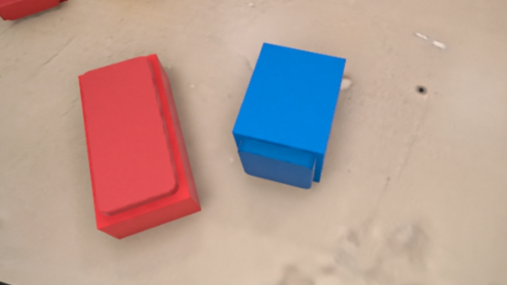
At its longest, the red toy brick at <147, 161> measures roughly 0.065 metres.
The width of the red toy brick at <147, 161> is 0.035 metres.
